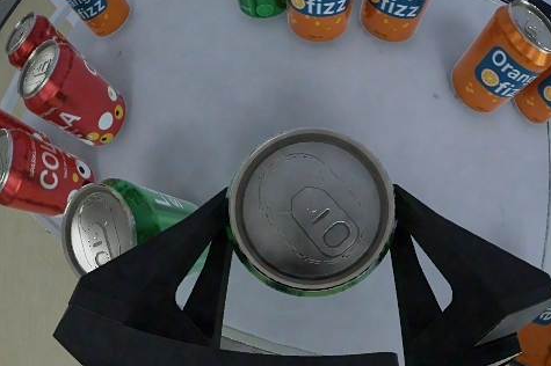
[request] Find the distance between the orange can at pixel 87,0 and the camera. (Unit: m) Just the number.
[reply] 0.211
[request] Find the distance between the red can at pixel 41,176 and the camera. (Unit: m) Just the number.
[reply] 0.139
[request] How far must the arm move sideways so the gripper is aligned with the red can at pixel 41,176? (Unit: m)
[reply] left by 0.214
